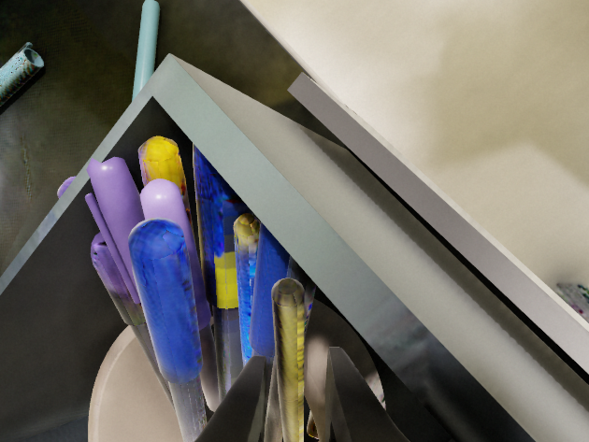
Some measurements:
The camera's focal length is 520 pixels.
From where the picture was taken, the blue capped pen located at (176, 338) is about 0.10 m away.
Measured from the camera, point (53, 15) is 0.26 m away.
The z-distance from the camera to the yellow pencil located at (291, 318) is 0.09 m.
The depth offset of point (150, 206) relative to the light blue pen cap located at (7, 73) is -0.16 m.
